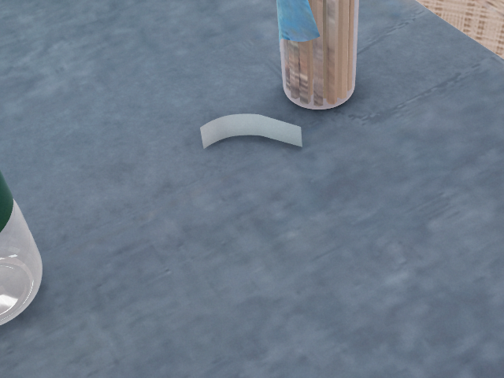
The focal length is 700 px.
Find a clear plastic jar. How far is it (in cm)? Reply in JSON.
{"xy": [318, 33], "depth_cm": 44.8}
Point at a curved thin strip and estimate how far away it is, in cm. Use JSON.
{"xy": [220, 124], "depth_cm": 46.9}
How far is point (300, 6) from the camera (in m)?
0.44
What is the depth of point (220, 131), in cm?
47.3
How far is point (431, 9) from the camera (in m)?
1.26
